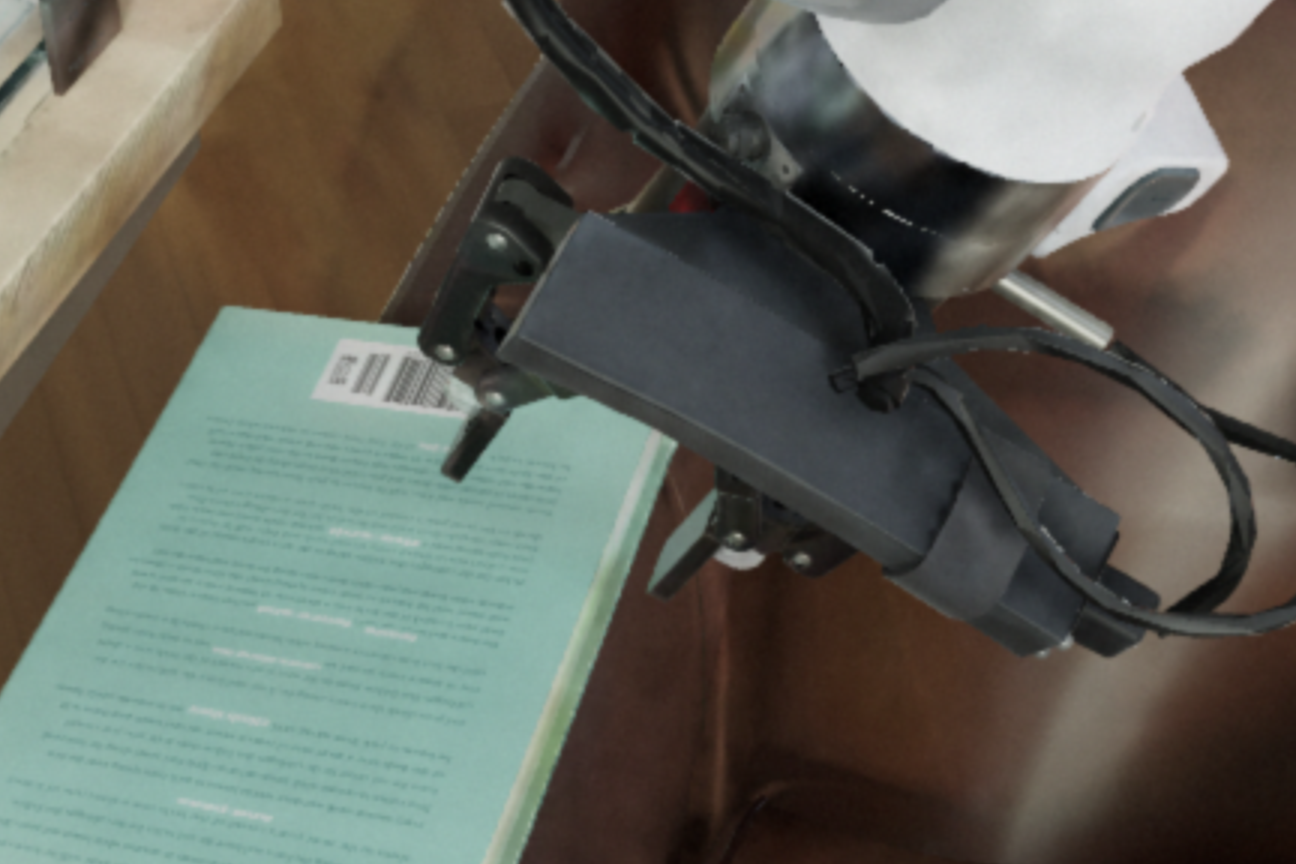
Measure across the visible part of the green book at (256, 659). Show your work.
Actual size ≈ 15.9 cm
Edge pixels: (63, 586), (551, 773)
Size in pixels = sqrt((551 - 63)^2 + (773 - 586)^2) = 523 px
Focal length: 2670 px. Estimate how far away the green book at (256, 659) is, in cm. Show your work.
Depth = focal length * actual size / size in pixels = 2670 * 15.9 / 523 = 81.2 cm
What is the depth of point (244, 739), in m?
0.75
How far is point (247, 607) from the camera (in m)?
0.79
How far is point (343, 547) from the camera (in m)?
0.80
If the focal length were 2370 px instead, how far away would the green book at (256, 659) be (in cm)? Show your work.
Depth = focal length * actual size / size in pixels = 2370 * 15.9 / 523 = 72.1 cm
